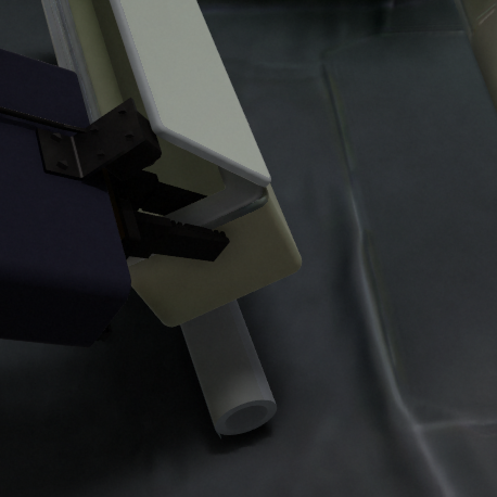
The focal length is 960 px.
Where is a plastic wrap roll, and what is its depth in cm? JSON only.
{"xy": [229, 373], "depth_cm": 58.9}
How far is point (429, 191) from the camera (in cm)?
75.3
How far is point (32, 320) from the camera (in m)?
0.398
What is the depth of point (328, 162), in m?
0.759
